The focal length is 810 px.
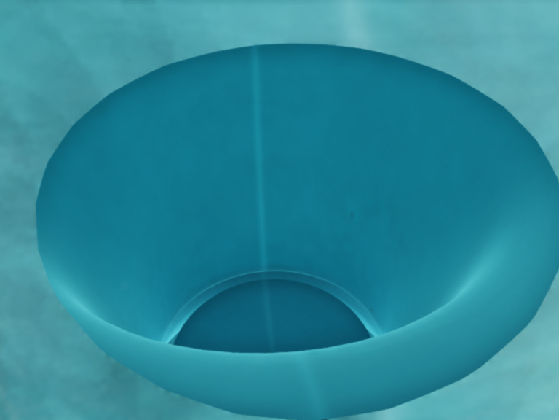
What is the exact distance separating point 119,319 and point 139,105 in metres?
0.017

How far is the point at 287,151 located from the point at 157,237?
0.046 ft

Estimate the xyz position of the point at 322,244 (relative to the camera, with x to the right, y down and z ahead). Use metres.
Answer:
(0.004, 0.003, 0.080)

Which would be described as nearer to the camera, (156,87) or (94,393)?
(94,393)

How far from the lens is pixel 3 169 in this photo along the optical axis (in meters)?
0.018

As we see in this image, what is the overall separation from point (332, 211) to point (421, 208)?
0.011m

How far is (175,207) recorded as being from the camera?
7.4 centimetres

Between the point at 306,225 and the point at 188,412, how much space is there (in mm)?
62

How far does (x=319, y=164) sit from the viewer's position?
75 mm

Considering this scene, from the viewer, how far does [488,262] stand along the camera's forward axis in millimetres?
53

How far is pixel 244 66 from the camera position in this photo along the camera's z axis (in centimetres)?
6.7

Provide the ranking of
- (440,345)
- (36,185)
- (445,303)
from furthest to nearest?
(445,303), (440,345), (36,185)

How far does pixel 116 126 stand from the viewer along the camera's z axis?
0.065 metres

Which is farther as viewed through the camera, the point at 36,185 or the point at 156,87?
the point at 156,87

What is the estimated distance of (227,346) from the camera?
79 mm

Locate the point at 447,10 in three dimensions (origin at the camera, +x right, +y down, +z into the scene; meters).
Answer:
(0.004, -0.004, 0.018)

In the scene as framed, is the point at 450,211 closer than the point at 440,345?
No

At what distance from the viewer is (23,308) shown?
0.018 metres

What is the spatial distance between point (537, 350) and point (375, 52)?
50mm

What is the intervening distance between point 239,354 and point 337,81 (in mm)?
31

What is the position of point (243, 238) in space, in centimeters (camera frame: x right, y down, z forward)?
(-0.4, 0.3, 8.0)

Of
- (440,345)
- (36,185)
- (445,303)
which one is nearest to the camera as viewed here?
(36,185)

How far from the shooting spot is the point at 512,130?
2.28 inches
